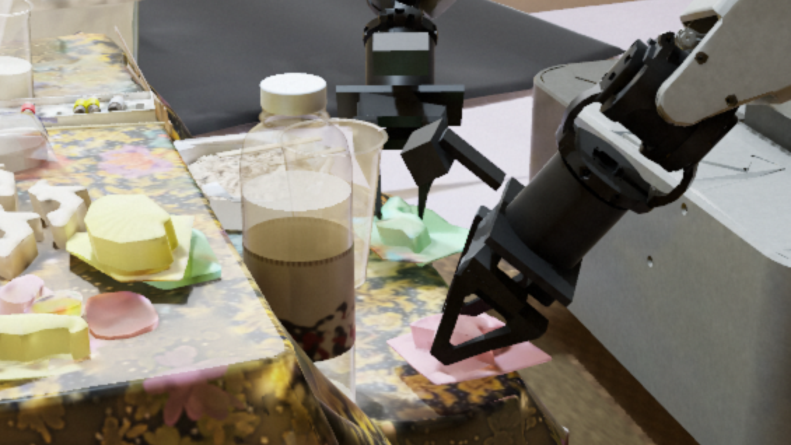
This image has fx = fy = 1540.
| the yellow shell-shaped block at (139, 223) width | 6.7cm |
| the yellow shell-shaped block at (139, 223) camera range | 89.5cm |
